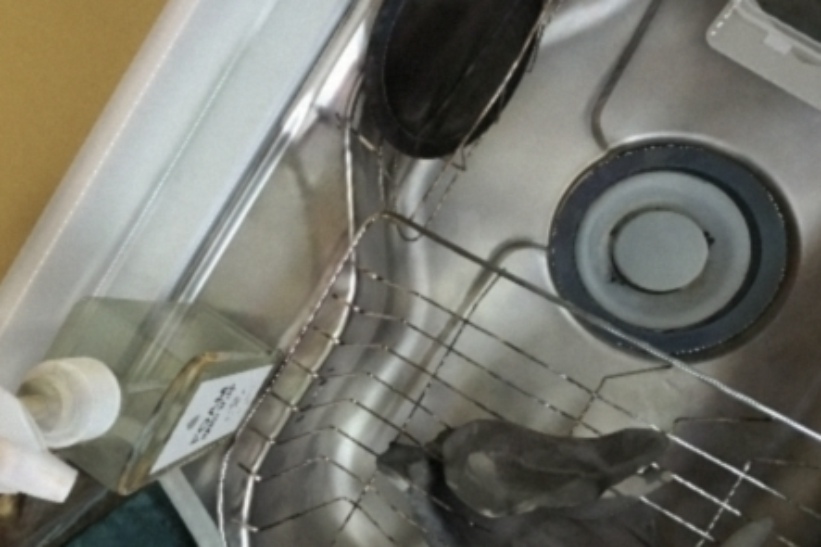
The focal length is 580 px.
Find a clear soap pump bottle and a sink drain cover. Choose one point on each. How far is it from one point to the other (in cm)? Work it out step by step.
Clear soap pump bottle: at (165, 416), depth ≈ 23.9 cm
Sink drain cover: at (686, 230), depth ≈ 51.6 cm
Gap across the image ≈ 40.2 cm
Depth gap = 51.6 − 23.9 = 27.7 cm
Total distance = √(gap across the image² + depth gap²) = √(40.2² + 27.7²) = 48.8 cm
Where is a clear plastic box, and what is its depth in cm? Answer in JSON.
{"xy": [742, 36], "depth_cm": 45.6}
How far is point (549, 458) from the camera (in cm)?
38.9
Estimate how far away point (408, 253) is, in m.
0.533
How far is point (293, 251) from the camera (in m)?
0.376
